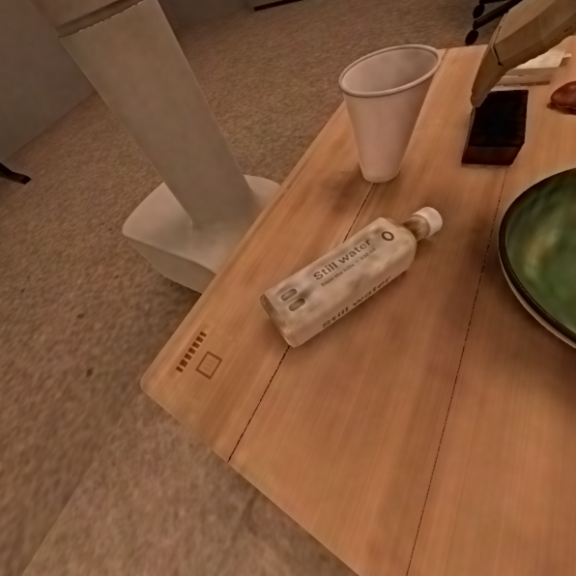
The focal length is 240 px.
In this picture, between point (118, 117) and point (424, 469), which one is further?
point (118, 117)

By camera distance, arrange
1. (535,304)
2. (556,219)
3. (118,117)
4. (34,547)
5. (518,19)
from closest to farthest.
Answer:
1. (535,304)
2. (518,19)
3. (556,219)
4. (118,117)
5. (34,547)

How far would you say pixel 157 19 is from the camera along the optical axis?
38.2 centimetres

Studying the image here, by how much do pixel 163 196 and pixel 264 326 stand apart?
0.765 meters

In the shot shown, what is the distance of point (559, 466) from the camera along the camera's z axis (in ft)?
0.489

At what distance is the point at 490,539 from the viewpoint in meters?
0.142

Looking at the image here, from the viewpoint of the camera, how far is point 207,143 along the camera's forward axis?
0.493 meters

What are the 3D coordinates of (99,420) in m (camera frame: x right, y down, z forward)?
(-0.612, 0.444, 0.793)

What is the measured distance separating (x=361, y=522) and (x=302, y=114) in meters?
1.788

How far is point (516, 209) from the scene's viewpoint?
0.204m

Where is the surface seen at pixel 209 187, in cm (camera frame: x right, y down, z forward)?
(-16.7, -21.5, 54.1)

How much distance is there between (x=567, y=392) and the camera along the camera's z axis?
167 mm

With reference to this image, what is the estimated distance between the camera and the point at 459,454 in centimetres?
16.8

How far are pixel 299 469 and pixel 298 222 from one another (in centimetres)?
29.5

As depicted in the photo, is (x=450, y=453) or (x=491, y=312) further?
(x=491, y=312)

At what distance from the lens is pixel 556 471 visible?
0.148m

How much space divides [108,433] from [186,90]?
94.9 centimetres
